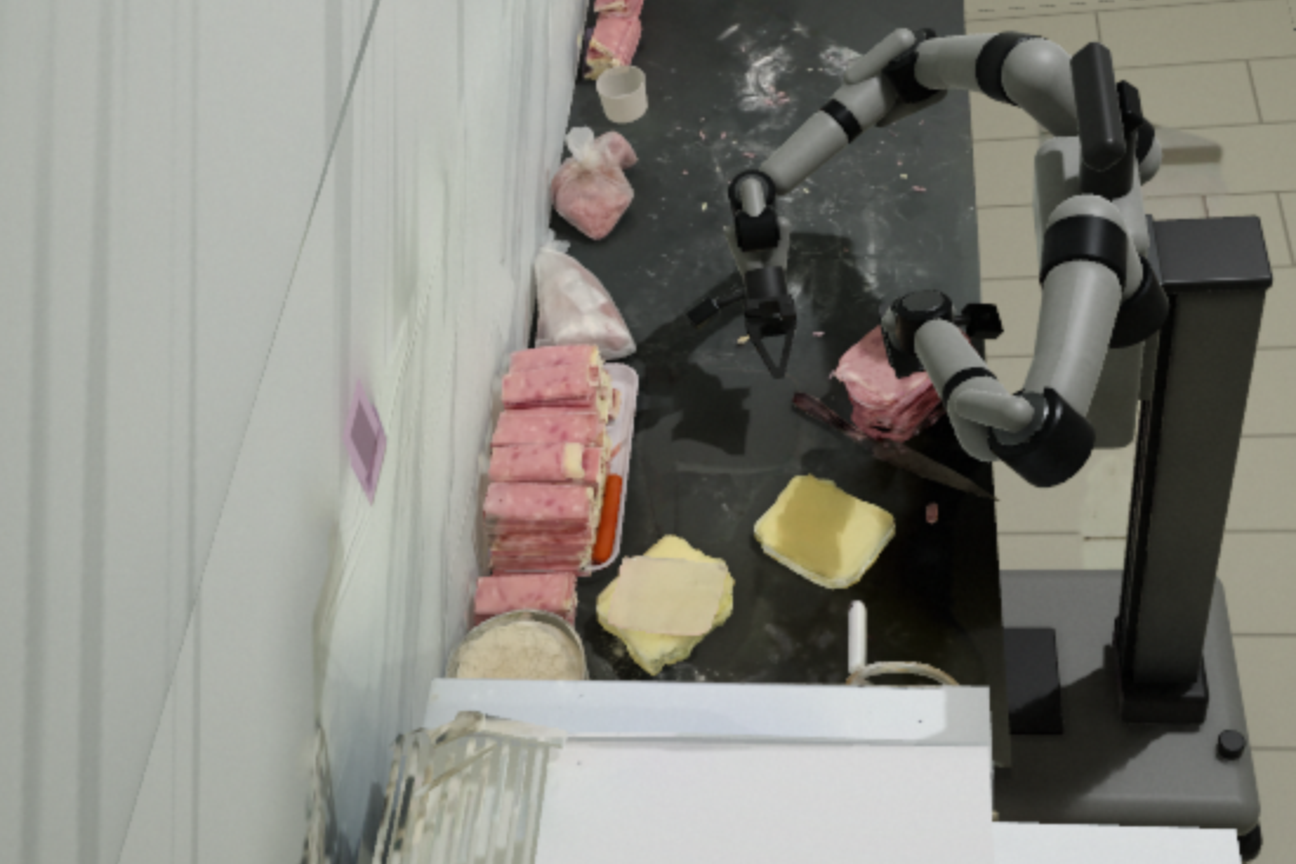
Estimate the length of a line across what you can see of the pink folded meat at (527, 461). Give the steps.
True size ~ 12.2 cm
Edge pixels: (490, 461), (582, 461)
Size in pixels = 582 - 490 = 92 px
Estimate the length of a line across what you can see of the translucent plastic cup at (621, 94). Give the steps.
True size ~ 10.2 cm
Edge pixels: (619, 65), (624, 122)
Size in pixels = sqrt((624 - 619)**2 + (122 - 65)**2) = 57 px
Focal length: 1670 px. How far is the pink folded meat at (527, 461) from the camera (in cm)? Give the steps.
Depth = focal length * true size / size in pixels = 1670 * 12.2 / 92 = 221.5 cm
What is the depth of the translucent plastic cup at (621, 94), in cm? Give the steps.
Depth = focal length * true size / size in pixels = 1670 * 10.2 / 57 = 298.8 cm
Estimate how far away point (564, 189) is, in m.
2.647
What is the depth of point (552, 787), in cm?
156.5
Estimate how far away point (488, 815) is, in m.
1.574
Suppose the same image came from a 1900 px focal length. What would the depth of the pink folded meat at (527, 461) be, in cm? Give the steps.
Depth = focal length * true size / size in pixels = 1900 * 12.2 / 92 = 252.0 cm
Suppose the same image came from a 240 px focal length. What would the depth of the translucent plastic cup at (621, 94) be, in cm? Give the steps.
Depth = focal length * true size / size in pixels = 240 * 10.2 / 57 = 42.9 cm
